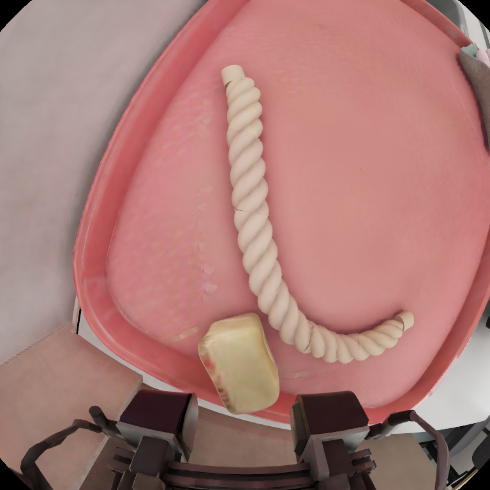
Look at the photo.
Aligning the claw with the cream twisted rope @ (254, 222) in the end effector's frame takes one centimetre right and eight centimetres up.
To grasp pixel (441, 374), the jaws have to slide right.
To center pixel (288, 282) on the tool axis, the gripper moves three centimetres right and five centimetres up.
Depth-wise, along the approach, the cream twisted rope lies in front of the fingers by two centimetres.
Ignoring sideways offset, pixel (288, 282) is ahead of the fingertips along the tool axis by four centimetres.
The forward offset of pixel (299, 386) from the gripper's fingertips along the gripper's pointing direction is three centimetres.
